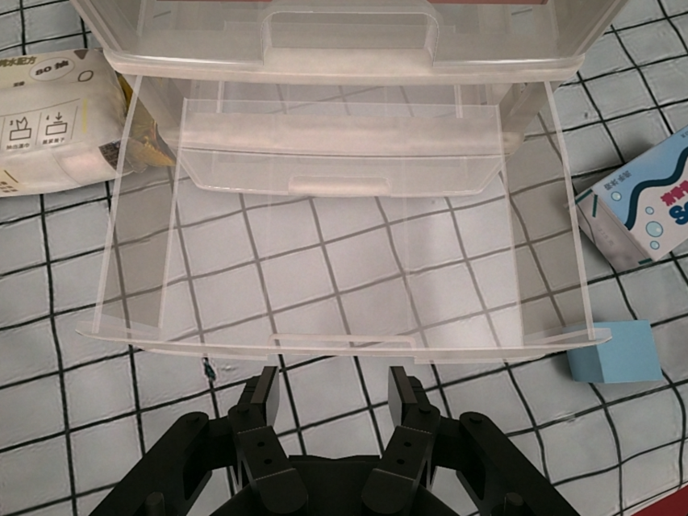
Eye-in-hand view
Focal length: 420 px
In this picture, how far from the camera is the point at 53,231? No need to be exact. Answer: 29 cm
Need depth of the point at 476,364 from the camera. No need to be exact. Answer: 27 cm
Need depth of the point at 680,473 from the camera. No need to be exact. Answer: 28 cm
